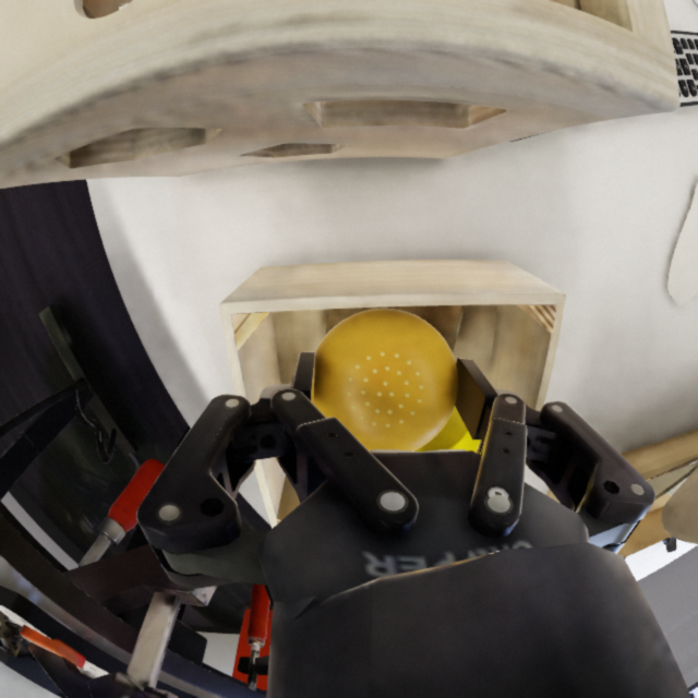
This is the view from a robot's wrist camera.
Depth reading at pixel [683, 469]?
Answer: 11.0 centimetres.
When you look at this picture and think about how far things are from the camera, which would you say is nearer, pixel [93, 459] or pixel [443, 195]?
Answer: Pixel [443, 195].
How far do you reckon pixel [491, 485] is from pixel [339, 278]?
Answer: 10.0 centimetres.
